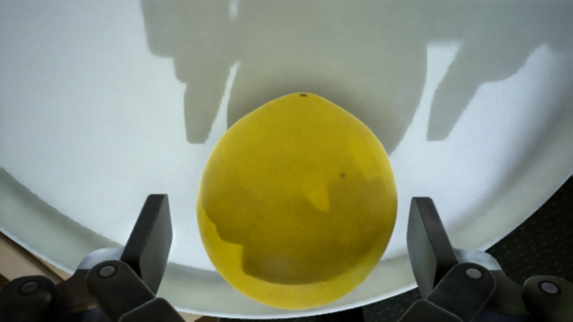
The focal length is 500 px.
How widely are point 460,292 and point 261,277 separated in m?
0.057

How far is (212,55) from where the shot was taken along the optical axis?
0.592 feet

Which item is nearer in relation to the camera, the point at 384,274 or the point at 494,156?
the point at 494,156

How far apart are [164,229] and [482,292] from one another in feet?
0.337

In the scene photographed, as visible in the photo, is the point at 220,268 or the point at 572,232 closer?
the point at 220,268

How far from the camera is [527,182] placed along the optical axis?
0.202 metres

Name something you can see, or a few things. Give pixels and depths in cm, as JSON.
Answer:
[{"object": "yellow lemon", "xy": [269, 199], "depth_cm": 14.3}]

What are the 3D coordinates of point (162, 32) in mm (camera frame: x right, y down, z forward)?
(-44, -45, 176)

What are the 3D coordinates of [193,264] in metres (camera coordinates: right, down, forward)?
(-0.043, 0.048, 0.230)

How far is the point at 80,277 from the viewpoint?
0.462ft

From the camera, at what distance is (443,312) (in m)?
0.118

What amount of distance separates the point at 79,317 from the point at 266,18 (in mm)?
111

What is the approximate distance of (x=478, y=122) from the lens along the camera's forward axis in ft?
0.641

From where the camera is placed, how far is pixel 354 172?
5.81 inches

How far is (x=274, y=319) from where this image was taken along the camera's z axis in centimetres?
127.3

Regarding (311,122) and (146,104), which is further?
(146,104)

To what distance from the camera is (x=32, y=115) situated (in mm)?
191

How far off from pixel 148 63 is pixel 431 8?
0.103 metres
